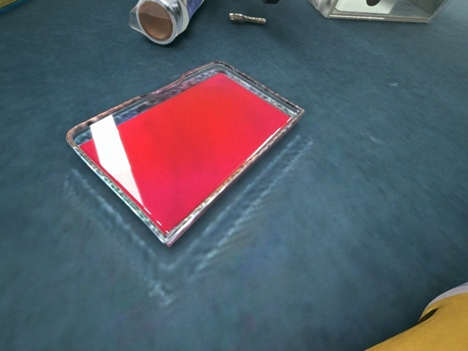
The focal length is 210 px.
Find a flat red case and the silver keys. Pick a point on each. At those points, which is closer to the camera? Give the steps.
Flat red case: pixel (174, 130), depth ≈ 12.4 cm
Silver keys: pixel (241, 17), depth ≈ 23.7 cm
Depths: 12.4 < 23.7
Closer: flat red case
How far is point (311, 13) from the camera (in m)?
0.301
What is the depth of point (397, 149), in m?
0.163
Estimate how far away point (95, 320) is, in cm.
8.1
